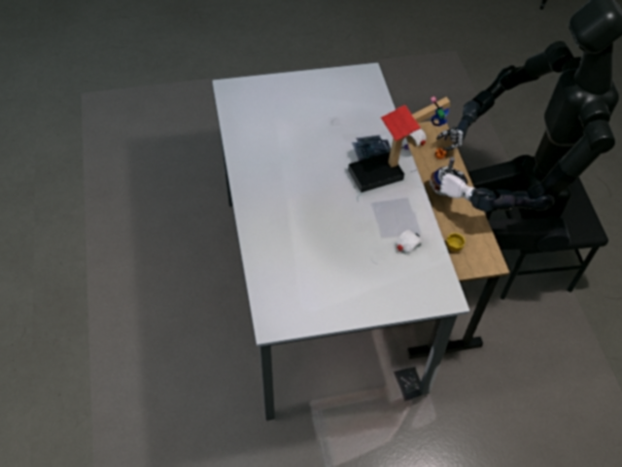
How far does the camera sit from the stand near (389,174)? Measure in meters. Just the number.
2.90
Distance from camera to the spot at pixel (109,185): does it exceed 6 m? Answer yes or no.
No
Is the spot at pixel (167,458) farther from the camera than the spot at pixel (611,282)? Answer yes or no.
No
Please tell me the depth of the spot at pixel (380,416) as seen from the camera. Measure in meters. Just the number.
3.14
Between the spot at pixel (404,341) and the stand near (389,174), what's the distance? Measure in meters. Just the number.
0.87
please estimate depth for the spot at pixel (46,287)
Measure in meters. Just the number.
3.46
